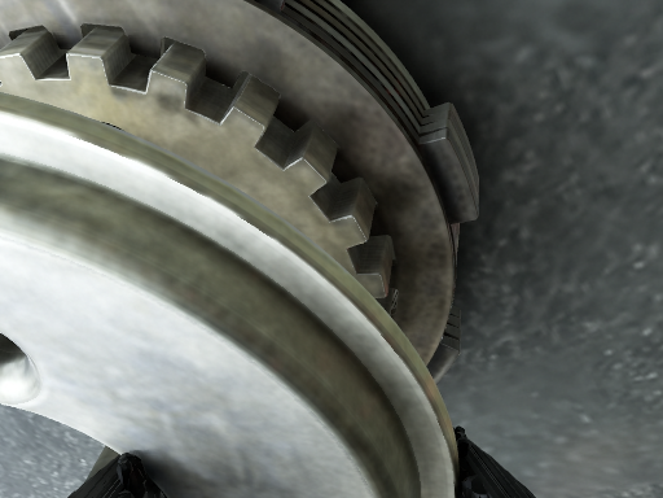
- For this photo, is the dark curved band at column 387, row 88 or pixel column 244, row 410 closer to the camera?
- pixel column 244, row 410
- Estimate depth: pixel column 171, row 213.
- 6.3 cm
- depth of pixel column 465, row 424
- 16.6 cm
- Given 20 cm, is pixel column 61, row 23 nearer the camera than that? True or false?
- true
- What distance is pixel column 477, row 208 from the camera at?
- 10.6 cm
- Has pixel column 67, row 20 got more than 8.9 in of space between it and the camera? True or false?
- false
